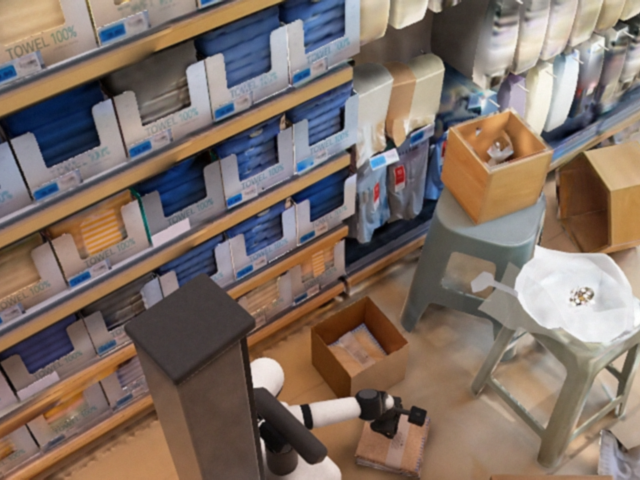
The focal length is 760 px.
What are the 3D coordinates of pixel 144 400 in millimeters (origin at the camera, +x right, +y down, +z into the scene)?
(-489, 447, 2107)

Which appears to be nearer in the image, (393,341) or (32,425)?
(32,425)

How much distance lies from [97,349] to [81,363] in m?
0.056

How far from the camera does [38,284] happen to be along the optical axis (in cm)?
161.3

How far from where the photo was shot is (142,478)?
82.35 inches

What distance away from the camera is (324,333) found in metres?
2.255

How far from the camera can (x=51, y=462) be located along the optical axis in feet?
6.522

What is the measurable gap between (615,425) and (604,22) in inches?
49.66

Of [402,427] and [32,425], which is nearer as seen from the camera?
[32,425]

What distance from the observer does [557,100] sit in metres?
2.583

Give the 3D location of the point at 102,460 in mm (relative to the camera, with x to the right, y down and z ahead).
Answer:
(-612, 621, 2127)

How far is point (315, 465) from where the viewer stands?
1.413 metres

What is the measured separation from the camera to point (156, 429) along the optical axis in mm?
2190

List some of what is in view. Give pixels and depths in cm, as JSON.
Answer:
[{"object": "light brown box", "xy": [589, 183], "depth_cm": 270.5}, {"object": "grey blue plastic stool", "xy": [518, 247], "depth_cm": 204.3}, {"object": "light green plastic stool", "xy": [581, 380], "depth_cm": 185.6}]

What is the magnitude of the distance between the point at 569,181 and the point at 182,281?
147.9cm

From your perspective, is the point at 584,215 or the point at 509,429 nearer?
the point at 509,429

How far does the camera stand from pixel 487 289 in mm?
2525

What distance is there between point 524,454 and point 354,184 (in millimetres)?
898
